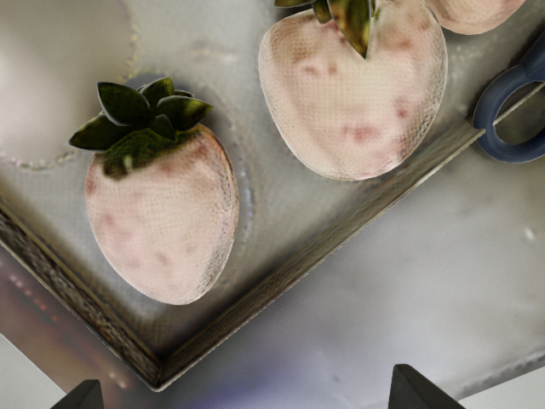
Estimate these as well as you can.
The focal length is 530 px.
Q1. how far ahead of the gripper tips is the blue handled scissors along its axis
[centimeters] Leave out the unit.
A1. 10.3

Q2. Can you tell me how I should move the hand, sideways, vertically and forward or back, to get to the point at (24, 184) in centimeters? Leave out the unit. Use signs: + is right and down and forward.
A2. -8.6, -0.3, 11.0

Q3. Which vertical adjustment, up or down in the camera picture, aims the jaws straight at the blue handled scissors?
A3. up

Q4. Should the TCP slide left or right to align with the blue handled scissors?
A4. right

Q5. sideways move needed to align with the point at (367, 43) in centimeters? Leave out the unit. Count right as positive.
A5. 3.7

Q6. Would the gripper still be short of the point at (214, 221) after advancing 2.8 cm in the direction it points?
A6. yes

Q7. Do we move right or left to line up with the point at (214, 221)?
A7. left

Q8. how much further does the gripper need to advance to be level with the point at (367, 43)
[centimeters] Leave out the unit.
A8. 7.8

